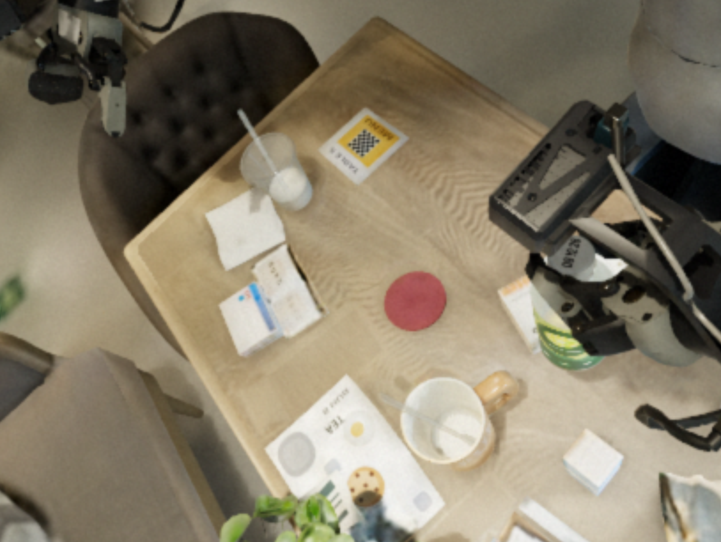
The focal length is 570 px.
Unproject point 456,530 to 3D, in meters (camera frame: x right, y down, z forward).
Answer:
(0.114, 0.308, 0.656)

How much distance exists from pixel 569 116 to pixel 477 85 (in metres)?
0.694

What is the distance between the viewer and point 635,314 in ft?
0.957

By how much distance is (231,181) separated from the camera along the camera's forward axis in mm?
1017

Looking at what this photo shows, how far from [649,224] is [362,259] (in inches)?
25.29

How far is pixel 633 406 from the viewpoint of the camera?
649 mm

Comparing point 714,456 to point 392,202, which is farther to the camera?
point 392,202

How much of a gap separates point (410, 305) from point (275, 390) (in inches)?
9.11

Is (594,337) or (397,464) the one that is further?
(397,464)

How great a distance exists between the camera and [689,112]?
2.126 ft

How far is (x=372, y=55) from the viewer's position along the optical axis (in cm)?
102.3

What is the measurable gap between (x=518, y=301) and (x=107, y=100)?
506mm

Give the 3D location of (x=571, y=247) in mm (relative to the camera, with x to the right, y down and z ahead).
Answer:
(143, -16, 387)

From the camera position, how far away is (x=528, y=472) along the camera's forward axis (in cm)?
65.7

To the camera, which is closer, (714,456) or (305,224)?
(714,456)

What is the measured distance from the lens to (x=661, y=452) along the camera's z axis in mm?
620

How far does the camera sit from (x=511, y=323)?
2.423ft
